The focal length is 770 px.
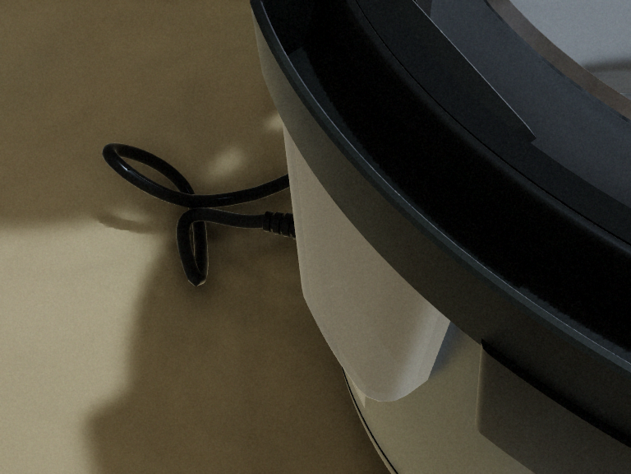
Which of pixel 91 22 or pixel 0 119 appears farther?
pixel 91 22

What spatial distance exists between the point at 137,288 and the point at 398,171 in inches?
10.34

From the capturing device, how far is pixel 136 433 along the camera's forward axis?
1.144 feet

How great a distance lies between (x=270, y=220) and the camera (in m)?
0.372

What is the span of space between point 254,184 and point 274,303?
78 mm

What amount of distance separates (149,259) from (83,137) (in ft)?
0.328

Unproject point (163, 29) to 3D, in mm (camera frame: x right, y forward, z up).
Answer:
(-100, 509, 136)

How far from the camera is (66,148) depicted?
450mm

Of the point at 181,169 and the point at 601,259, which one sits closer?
the point at 601,259

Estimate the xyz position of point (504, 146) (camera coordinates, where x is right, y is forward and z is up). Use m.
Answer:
(0.033, 0.135, 0.016)

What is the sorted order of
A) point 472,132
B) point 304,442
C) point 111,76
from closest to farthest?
point 472,132
point 304,442
point 111,76

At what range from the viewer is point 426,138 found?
148mm

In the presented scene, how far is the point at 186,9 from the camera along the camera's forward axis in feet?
1.707

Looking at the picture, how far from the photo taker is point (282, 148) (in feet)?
1.463

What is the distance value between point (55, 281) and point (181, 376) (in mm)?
88

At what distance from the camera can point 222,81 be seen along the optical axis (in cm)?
47.9

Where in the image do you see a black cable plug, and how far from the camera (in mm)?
[270,222], 372 mm

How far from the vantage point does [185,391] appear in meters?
0.360
